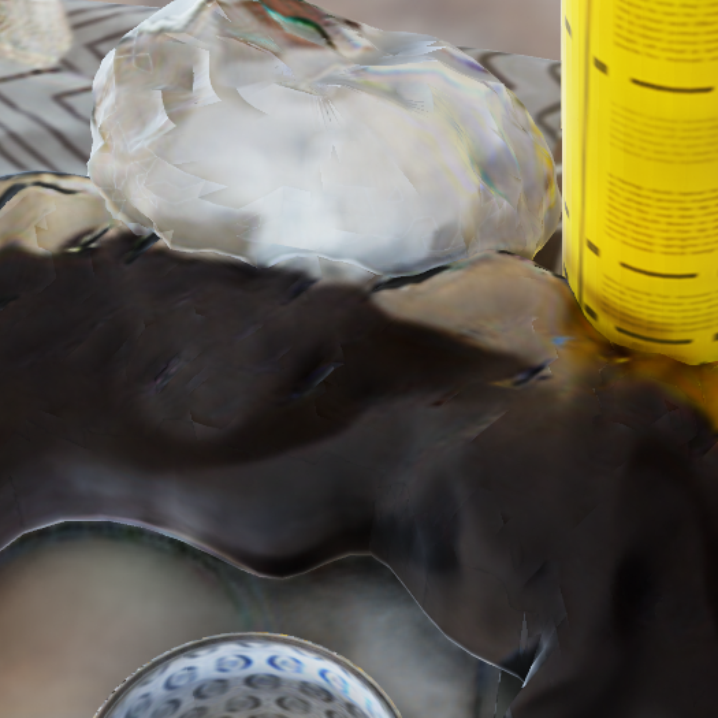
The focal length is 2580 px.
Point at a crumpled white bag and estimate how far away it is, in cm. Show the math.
Position in the image: (421, 129)
Edges: (91, 115), (549, 148)
Span in the image = √((549 − 91)² + (148 − 115)²) = 459 px
True span ≈ 12.9 cm
Distance = focal length × true span ÷ span in the image = 2580 × 12.9 ÷ 459 = 72.5 cm
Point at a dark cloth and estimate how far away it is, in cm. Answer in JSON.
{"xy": [510, 398], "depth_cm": 66.3}
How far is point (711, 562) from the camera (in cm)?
65.4
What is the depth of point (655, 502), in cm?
66.2
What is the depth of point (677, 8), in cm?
56.6
